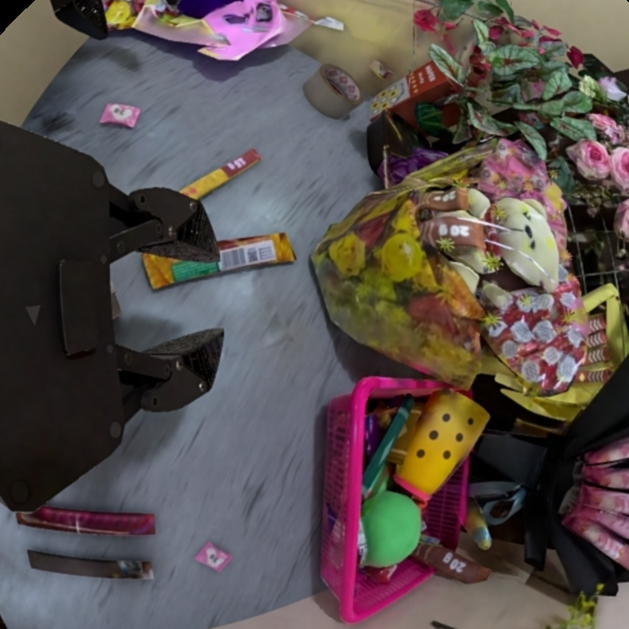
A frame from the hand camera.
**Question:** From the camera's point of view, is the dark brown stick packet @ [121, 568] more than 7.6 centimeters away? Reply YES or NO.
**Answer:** YES

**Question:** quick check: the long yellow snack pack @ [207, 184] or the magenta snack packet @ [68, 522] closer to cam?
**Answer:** magenta snack packet

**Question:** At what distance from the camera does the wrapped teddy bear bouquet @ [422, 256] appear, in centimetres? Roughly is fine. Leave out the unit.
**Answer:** 25

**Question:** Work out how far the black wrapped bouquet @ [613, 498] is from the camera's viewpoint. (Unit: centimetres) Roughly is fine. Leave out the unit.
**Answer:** 20

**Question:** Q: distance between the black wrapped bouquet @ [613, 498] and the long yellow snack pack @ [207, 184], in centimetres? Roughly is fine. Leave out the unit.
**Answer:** 60

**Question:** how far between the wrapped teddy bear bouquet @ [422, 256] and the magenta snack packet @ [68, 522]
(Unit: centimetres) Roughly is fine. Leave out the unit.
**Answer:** 39

